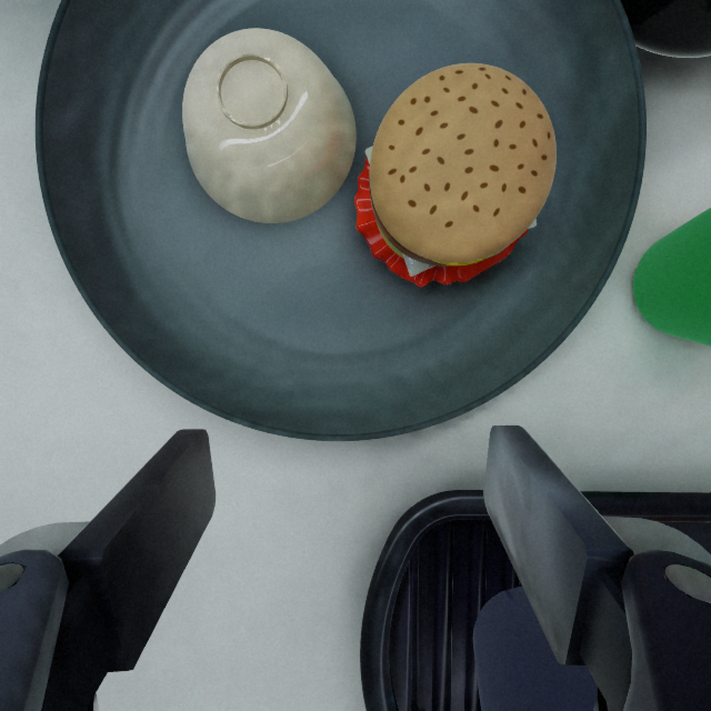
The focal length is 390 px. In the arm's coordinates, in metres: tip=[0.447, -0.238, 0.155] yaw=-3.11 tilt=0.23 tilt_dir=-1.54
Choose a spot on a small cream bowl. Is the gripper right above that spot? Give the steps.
Small cream bowl: pixel (248, 126)
Going straight down, the gripper lands at: (352, 395)
Gap right in the picture ≈ -0.041 m
Gap up in the picture ≈ 0.111 m
Picture right, in the arm's axes = (cos(yaw), sin(yaw)) = (cos(-3.11), sin(-3.11)) = (-1.000, -0.032)
Picture up, in the arm's axes = (-sin(yaw), cos(yaw)) = (0.032, -1.000)
Move = gap right × picture right + gap up × picture up = -0.041 × (-1.000, -0.032) + 0.111 × (0.032, -1.000) = (0.045, -0.110) m
New position = tip + move = (0.447, -0.238) + (0.045, -0.110) = (0.492, -0.348) m
Length of the move = √(0.045² + (-0.110)²) = 0.119 m
Lined up (within 0.02 m)? 0.119 ≥ 0.02, so no
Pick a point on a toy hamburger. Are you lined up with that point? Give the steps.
Toy hamburger: pixel (446, 198)
Going straight down, the gripper lands at: (352, 395)
Gap right in the picture ≈ 0.031 m
Gap up in the picture ≈ 0.074 m
Picture right, in the arm's axes = (cos(yaw), sin(yaw)) = (cos(-3.11), sin(-3.11)) = (-1.000, -0.032)
Picture up, in the arm's axes = (-sin(yaw), cos(yaw)) = (0.032, -1.000)
Move = gap right × picture right + gap up × picture up = 0.031 × (-1.000, -0.032) + 0.074 × (0.032, -1.000) = (-0.029, -0.075) m
New position = tip + move = (0.447, -0.238) + (-0.029, -0.075) = (0.418, -0.313) m
Length of the move = √((-0.029)² + (-0.075)²) = 0.080 m
Lined up (within 0.02 m)? 0.080 ≥ 0.02, so no
